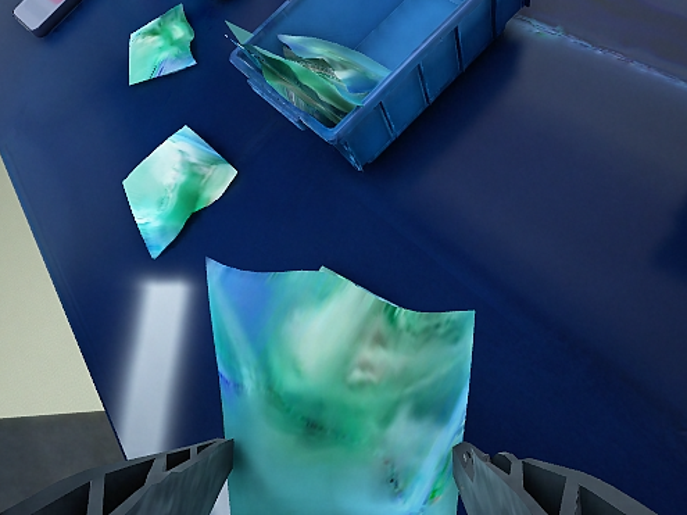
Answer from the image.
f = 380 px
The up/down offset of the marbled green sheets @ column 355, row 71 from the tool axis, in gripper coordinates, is 15 cm up.
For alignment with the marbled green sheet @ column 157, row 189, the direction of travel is left.
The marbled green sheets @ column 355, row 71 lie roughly 17 cm from the fingertips.
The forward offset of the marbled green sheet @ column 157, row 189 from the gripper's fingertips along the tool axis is 14 cm.
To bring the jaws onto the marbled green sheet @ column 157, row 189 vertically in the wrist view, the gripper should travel 10 cm up.
